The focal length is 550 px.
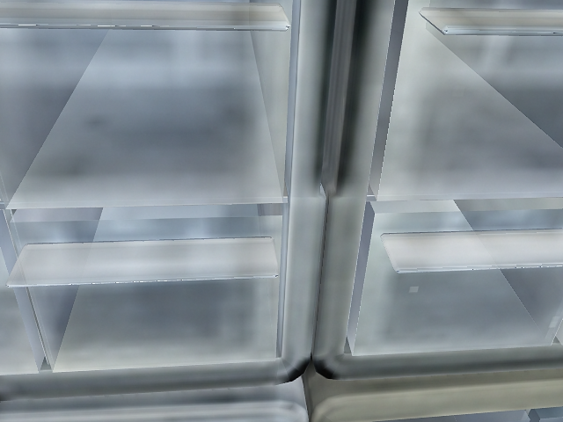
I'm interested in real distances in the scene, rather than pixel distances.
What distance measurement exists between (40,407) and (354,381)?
95 mm

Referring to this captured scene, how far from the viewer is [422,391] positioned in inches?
6.77

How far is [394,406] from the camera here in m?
0.173

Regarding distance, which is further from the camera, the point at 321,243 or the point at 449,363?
the point at 449,363

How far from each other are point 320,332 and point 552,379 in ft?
0.265

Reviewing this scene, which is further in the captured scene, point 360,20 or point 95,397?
point 95,397

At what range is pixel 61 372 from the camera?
6.17 inches

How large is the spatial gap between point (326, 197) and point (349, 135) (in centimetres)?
2.0

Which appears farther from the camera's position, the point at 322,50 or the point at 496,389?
the point at 496,389

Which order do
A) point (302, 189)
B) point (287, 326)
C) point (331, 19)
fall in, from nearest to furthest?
point (331, 19), point (302, 189), point (287, 326)

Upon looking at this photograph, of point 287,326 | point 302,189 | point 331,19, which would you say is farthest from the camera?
point 287,326

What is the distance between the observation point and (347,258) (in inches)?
5.71

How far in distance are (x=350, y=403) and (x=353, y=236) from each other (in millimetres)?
60

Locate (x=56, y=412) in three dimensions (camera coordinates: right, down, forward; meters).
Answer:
(-0.066, 0.059, 0.160)

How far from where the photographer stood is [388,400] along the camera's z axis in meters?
0.171

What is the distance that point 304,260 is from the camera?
5.63 inches

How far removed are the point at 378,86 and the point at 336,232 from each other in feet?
0.129

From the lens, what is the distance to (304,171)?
12.8 cm

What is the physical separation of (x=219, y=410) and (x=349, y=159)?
0.087 m

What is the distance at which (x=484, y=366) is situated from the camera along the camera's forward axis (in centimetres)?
17.5

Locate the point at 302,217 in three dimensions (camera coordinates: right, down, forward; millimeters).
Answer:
(5, 2, 135)

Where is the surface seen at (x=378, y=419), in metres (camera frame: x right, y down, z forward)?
(0.031, 0.067, 0.176)

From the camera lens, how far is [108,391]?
0.163m
